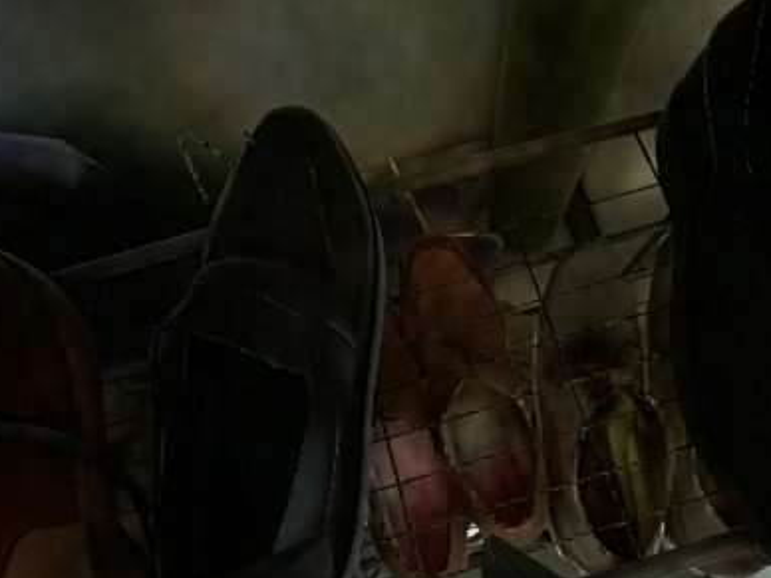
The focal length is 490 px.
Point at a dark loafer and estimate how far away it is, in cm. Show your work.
Pixel: (221, 489)
Endpoints: (151, 347), (377, 366)
Size in pixels = √((377 − 151)² + (366 − 347)²) = 227 px
True size ≈ 11.5 cm
Depth = focal length × true size ÷ size in pixels = 490 × 11.5 ÷ 227 = 24.8 cm
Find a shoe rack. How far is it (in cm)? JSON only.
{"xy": [718, 549], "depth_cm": 26.8}
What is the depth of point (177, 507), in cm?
23.4
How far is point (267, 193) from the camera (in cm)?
28.7
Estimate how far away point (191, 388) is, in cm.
25.5
